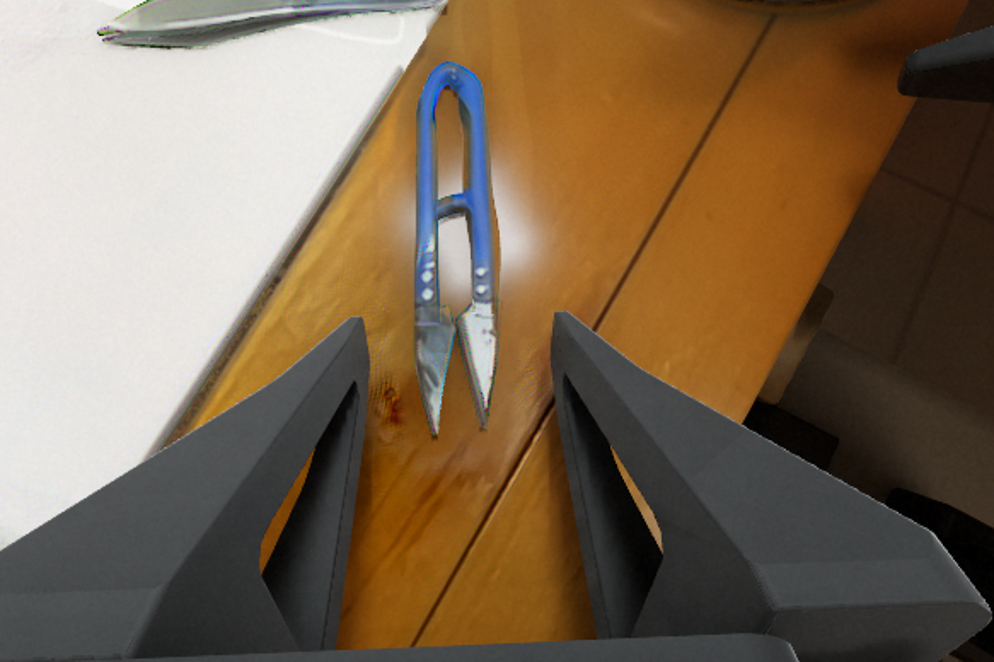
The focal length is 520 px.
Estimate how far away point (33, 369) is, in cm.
15.1
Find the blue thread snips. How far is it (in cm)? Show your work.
Position in the image: (479, 212)
Edges: (414, 248), (501, 248)
Apparent size = 501 - 414 = 87 px
Actual size: about 2.6 cm
Distance from the camera = focal length * actual size / apparent size = 520 * 2.6 / 87 = 15.5 cm
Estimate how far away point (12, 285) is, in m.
0.15
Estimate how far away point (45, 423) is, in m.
0.15
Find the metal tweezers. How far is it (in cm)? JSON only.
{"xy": [161, 21], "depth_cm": 15.3}
